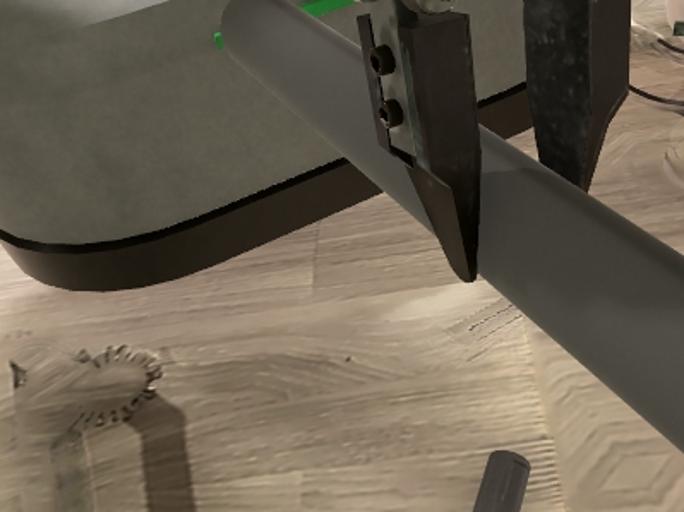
**Does the spot at pixel (539, 96) or the spot at pixel (174, 48) sit farther from the camera?**
the spot at pixel (174, 48)

**What's the distance between the spot at pixel (235, 235) and the spot at pixel (66, 67) (cm)?**
16.2 centimetres

**So how far away from us is the spot at pixel (235, 235) in this picture (cm)?**
55.3 centimetres

**Check: the spot at pixel (458, 5) nearer than 40 centimetres to camera?**
no

**What distance separates the spot at pixel (66, 67) from the camera (cm)?**
45.9 centimetres

**I'd like to know the distance between the spot at pixel (539, 96) and the spot at pixel (174, 48). [cm]**
36.0 centimetres

**how far is it the spot at pixel (167, 101) to the spot at pixel (131, 83)
[cm]**
2.5 centimetres

**Guess how far the spot at pixel (131, 83) is from the lens. [cm]**
46.7 centimetres

